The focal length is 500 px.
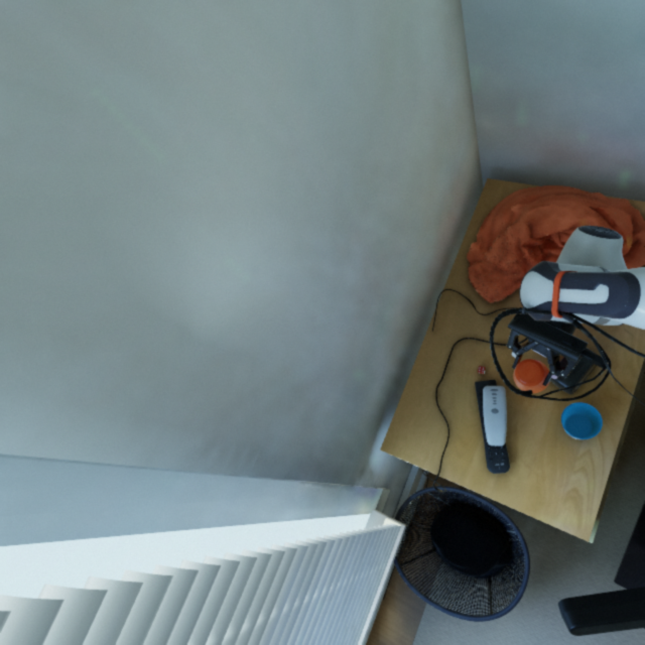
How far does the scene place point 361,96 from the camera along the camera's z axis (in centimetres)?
74.0

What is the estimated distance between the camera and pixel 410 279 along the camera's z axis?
1.19 metres

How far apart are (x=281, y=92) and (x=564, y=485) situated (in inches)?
38.74

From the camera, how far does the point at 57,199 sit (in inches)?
15.16

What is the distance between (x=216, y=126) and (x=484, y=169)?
1.14 metres

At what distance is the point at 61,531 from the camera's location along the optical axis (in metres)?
0.48

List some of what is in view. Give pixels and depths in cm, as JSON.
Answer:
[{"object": "black mesh basket", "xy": [481, 547], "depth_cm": 159.1}, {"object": "blue cup", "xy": [586, 421], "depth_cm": 110.1}, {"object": "white remote control", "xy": [492, 395], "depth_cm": 113.8}]

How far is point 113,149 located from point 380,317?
2.444 ft

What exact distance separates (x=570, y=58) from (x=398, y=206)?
17.76 inches

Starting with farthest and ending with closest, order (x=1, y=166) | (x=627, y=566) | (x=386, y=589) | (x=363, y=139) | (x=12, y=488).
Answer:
(x=386, y=589), (x=627, y=566), (x=363, y=139), (x=12, y=488), (x=1, y=166)

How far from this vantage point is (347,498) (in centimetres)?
123.0

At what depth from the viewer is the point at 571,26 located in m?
0.92

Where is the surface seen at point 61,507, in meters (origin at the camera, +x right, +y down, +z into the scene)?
(-0.246, 0.175, 0.468)

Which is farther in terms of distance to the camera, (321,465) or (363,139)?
(321,465)

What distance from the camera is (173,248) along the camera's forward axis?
50.4 cm

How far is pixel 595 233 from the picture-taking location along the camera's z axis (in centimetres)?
83.4

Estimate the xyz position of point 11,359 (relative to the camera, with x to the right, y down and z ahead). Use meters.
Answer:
(-0.245, 0.029, 0.390)

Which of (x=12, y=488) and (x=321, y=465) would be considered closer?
(x=12, y=488)
